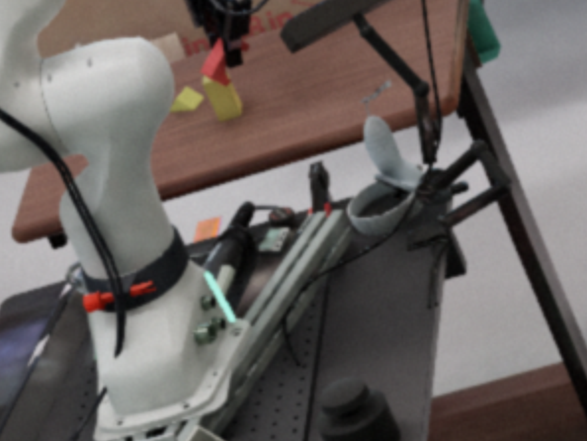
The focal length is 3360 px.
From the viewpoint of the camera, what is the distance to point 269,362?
3.808 metres

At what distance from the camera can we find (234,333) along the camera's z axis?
3.794m

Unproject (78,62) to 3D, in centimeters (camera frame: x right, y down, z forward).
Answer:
(-23.2, -17.1, 362.8)

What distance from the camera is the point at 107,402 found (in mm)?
3766

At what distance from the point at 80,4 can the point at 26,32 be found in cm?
92.5

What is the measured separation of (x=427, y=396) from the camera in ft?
11.984

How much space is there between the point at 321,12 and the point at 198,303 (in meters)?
0.385

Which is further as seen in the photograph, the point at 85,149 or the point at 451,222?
the point at 451,222

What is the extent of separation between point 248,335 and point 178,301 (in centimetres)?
10.5

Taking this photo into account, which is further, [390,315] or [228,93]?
[228,93]

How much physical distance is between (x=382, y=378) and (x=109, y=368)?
0.301 m

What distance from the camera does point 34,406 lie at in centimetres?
393.7

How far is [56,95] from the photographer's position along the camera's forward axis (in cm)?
362.1

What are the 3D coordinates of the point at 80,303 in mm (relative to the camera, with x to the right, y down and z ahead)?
(-260, 101, 4106)

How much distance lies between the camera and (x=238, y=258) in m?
4.008

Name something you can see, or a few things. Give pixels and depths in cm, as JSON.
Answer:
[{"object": "black stepped cylinder", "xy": [364, 412], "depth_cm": 356.6}, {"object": "dark flat panel", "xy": [8, 434], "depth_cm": 389.1}, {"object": "hand controller", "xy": [406, 182], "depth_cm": 398.4}]

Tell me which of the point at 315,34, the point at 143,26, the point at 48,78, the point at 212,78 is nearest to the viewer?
the point at 48,78

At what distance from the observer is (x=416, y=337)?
12.322ft
